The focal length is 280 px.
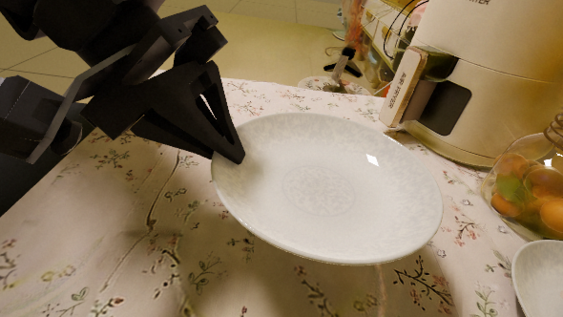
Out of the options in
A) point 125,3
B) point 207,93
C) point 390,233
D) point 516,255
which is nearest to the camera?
point 125,3

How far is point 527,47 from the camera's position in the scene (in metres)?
0.319

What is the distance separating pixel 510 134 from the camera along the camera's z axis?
0.369 metres

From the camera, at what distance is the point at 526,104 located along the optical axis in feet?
1.136

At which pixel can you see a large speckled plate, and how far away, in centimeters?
(349,211), 21.4 centimeters

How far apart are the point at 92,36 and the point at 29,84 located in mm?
54

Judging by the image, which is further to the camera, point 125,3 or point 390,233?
point 390,233

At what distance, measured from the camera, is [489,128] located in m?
0.372

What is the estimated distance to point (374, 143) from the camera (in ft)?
0.869

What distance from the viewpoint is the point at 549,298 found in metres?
0.254

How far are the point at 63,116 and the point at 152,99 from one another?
2.12 inches

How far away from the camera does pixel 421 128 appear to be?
433 millimetres

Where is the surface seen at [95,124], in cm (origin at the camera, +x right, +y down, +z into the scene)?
(-12.8, -2.3, 19.3)

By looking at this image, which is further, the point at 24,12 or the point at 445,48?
the point at 445,48

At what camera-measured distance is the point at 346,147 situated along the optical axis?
0.273 metres

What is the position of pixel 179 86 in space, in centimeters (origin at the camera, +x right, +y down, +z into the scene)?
(-6.3, -4.5, 17.4)

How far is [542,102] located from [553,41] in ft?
0.237

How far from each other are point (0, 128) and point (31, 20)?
0.114 metres
